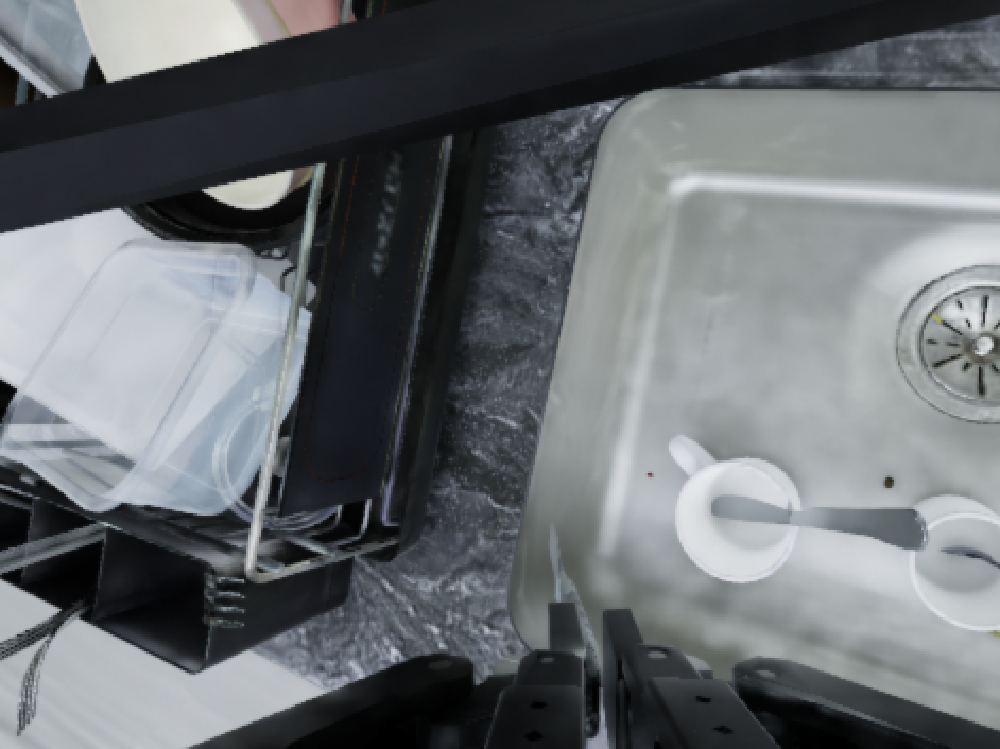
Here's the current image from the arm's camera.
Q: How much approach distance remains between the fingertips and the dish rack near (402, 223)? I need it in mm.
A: approx. 215 mm
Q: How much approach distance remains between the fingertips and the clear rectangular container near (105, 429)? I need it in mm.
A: approx. 256 mm
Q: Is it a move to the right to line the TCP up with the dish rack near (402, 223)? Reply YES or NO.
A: NO
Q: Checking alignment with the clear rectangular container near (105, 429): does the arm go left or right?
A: left
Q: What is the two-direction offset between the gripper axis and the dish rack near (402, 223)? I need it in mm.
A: left by 98 mm, up by 170 mm
